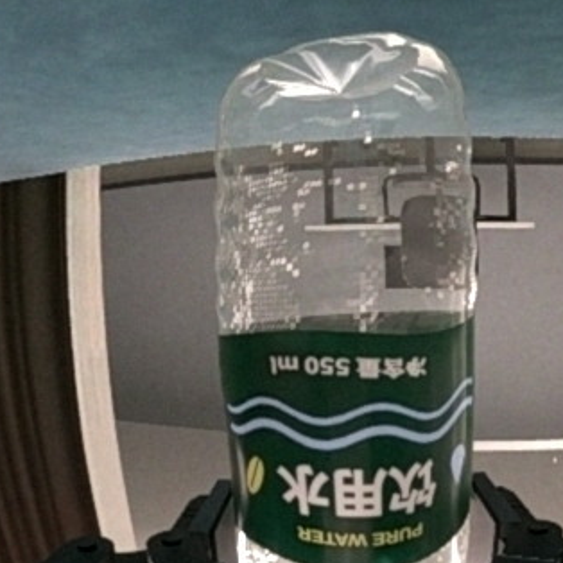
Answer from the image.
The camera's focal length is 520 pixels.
(1) I'd like the distance from the camera to pixel (217, 97). Tell me briefly.
Solution: Maybe 202 mm.
(2) Give me the range from the camera to the clear plastic bottle located at (381, 492). Tell me briefly.
Solution: Roughly 100 mm from the viewpoint.
(3) How far is pixel (112, 517) from me, looking through this camera? Tell me briefly.
Solution: Maybe 407 mm.
